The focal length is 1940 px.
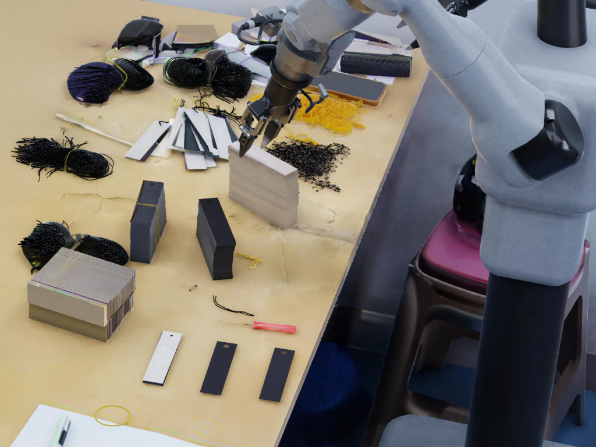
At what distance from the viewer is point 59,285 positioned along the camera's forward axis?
9.462ft

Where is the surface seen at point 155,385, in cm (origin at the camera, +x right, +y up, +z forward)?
(-20.7, -23.5, 281.4)

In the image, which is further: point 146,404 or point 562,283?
point 562,283

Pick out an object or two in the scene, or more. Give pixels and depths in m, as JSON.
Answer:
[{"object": "white tag", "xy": [256, 155], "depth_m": 3.164}]

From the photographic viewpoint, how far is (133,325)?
2934mm

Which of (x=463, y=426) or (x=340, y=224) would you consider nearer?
(x=340, y=224)

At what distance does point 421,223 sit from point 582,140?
126.7 centimetres

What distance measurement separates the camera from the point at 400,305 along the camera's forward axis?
368.1 cm

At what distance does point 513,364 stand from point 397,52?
795 millimetres

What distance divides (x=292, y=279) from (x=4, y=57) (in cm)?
86.1

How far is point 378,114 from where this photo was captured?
11.555 ft

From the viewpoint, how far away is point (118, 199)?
3.227 metres

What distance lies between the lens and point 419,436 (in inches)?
138.96

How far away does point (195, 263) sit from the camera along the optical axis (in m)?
3.084

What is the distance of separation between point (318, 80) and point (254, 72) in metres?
0.120

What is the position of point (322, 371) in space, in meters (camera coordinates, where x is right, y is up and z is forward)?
(0.052, -0.312, 4.090)

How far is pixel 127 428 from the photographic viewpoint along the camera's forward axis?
2.726 m
